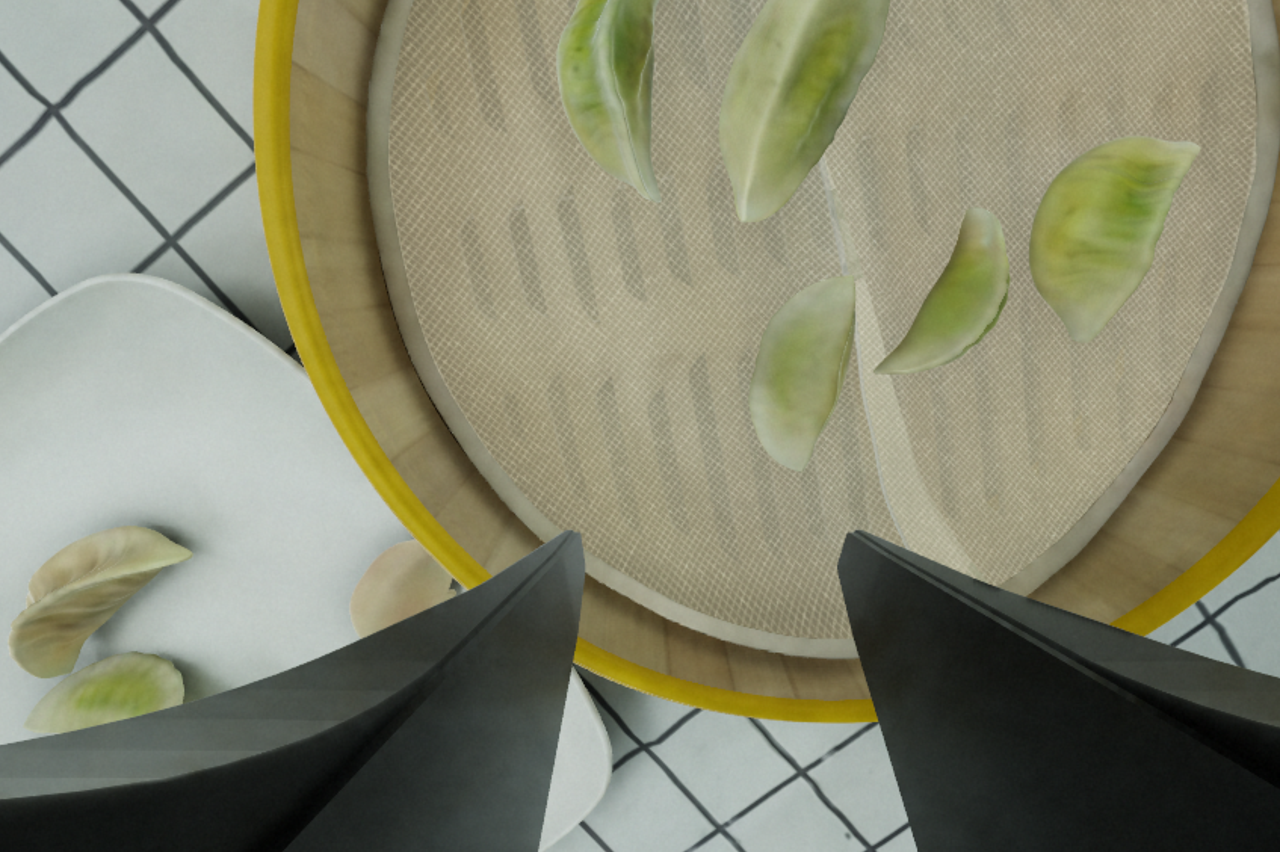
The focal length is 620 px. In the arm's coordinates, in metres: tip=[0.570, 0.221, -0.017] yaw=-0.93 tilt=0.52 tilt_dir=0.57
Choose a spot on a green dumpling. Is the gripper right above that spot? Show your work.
Green dumpling: pixel (789, 376)
Where the gripper would land: (687, 447)
Error right in the picture ~ 0.026 m
Error up in the picture ~ 0.023 m
Picture right, in the arm's axes = (cos(yaw), sin(yaw)) = (cos(-0.93), sin(-0.93)) = (0.598, -0.802)
Picture up, in the arm's axes = (-sin(yaw), cos(yaw)) = (0.802, 0.598)
Move = error right * picture right + error up * picture up = 0.026 * (0.598, -0.802) + 0.023 * (0.802, 0.598) = (0.034, -0.007) m
Target = tip + move = (0.570, 0.221) + (0.034, -0.007) = (0.604, 0.214) m
Distance to move = sqrt(0.034**2 + (-0.007)**2) = 0.035 m
Lined up (within 0.02 m)? 0.035 >= 0.02, so no
